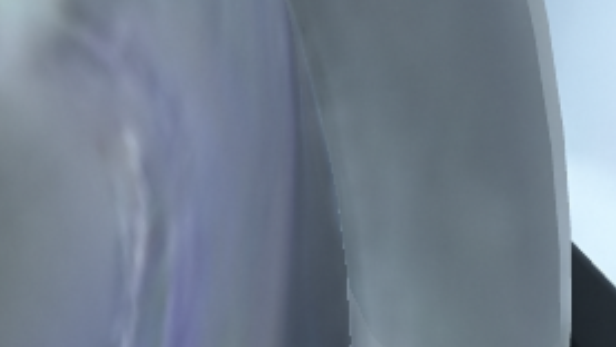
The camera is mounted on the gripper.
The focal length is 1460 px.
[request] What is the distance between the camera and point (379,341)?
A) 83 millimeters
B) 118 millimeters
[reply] A
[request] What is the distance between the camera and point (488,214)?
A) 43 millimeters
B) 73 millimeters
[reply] B
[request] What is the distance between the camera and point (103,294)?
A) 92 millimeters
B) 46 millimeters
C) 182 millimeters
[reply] C
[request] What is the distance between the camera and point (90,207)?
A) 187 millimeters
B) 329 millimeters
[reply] A
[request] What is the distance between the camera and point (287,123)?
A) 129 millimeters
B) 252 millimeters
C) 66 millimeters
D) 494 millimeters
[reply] A
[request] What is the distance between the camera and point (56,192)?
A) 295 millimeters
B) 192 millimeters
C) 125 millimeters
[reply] B
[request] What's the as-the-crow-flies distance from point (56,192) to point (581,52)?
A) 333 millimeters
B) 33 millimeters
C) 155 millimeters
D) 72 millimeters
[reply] D
